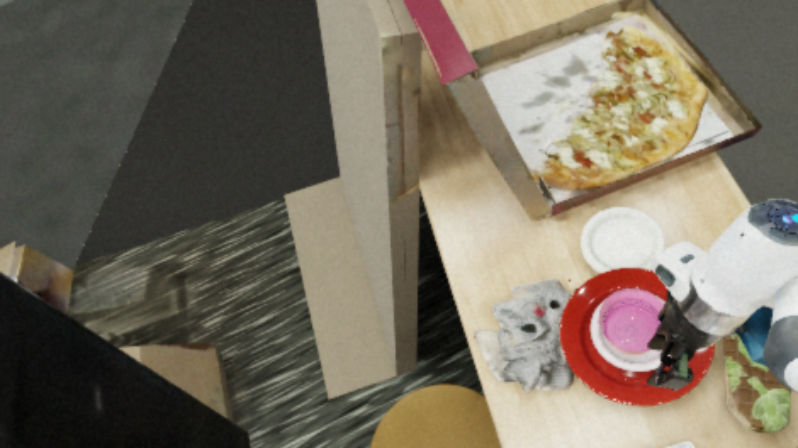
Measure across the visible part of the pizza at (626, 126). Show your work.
Real size ~ 21.9 cm
Endpoints: (587, 105), (676, 154)
Size in pixels = sqrt((676 - 587)**2 + (154 - 105)**2) = 102 px
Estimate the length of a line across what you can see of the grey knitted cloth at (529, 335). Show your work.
Real size ~ 15.5 cm
Endpoints: (474, 337), (560, 335)
Size in pixels = sqrt((560 - 474)**2 + (337 - 335)**2) = 86 px
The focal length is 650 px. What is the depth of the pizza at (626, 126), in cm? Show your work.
Distance from the camera = focal length * real size / size in pixels = 650 * 21.9 / 102 = 139.6 cm
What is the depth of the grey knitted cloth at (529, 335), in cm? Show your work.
Distance from the camera = focal length * real size / size in pixels = 650 * 15.5 / 86 = 117.2 cm
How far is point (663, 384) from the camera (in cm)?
88.4
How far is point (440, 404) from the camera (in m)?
1.479
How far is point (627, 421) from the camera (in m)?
1.083
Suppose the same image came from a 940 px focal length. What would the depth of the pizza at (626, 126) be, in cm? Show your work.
Distance from the camera = focal length * real size / size in pixels = 940 * 21.9 / 102 = 201.8 cm
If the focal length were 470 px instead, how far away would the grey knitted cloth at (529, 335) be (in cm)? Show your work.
Distance from the camera = focal length * real size / size in pixels = 470 * 15.5 / 86 = 84.7 cm
